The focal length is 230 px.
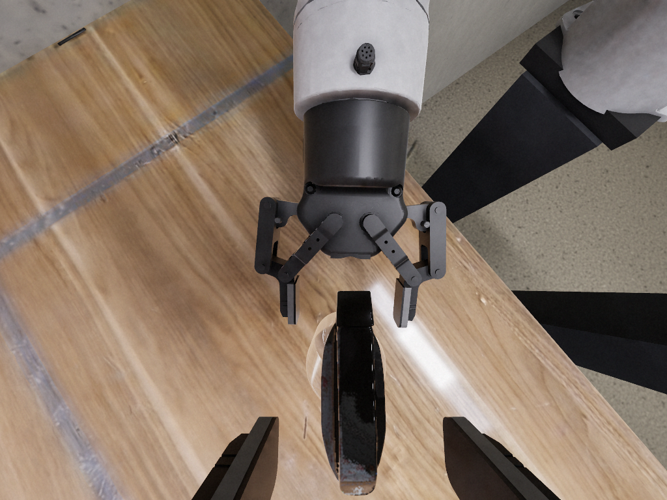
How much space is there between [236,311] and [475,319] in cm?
27.9

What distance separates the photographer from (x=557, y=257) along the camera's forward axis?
1165 millimetres

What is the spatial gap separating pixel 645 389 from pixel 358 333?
182.4 cm

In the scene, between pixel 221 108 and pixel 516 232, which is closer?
pixel 221 108

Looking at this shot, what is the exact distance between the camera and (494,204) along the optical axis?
1.208m

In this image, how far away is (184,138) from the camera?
1.007ft

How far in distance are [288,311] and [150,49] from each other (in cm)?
42.2

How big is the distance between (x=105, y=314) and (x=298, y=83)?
12.86 inches

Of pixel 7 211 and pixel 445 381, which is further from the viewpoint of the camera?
pixel 7 211

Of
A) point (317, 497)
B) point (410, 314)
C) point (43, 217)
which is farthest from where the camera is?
point (43, 217)

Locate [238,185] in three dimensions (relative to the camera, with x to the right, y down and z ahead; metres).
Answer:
(-0.120, -0.082, 0.297)

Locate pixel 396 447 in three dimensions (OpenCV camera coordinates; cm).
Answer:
(6.7, 21.2, 25.1)

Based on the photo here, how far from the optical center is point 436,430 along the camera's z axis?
9.99 inches

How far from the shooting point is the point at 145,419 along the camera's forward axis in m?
0.254

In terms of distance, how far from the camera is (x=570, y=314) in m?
0.602

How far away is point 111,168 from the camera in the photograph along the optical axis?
0.983 ft

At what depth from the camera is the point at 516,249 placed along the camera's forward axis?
1171 millimetres
